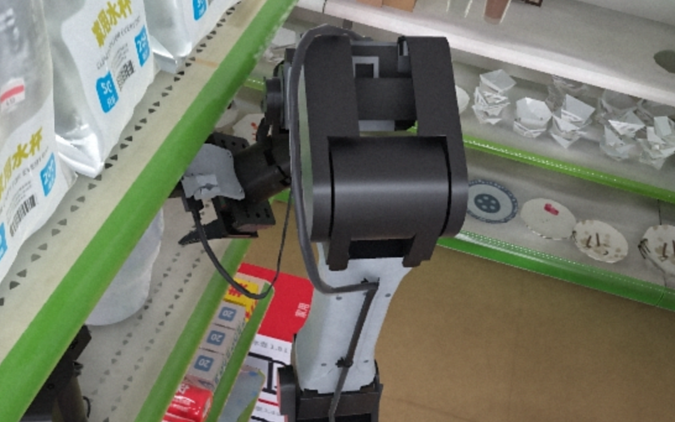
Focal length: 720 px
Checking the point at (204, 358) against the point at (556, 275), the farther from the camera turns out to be the point at (556, 275).
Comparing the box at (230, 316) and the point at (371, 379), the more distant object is the box at (230, 316).
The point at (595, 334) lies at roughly 213.7 cm from the camera.
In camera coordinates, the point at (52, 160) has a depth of 48.4 cm.
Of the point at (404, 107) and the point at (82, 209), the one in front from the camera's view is the point at (404, 107).
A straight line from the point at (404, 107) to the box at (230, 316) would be 71.3 cm long.
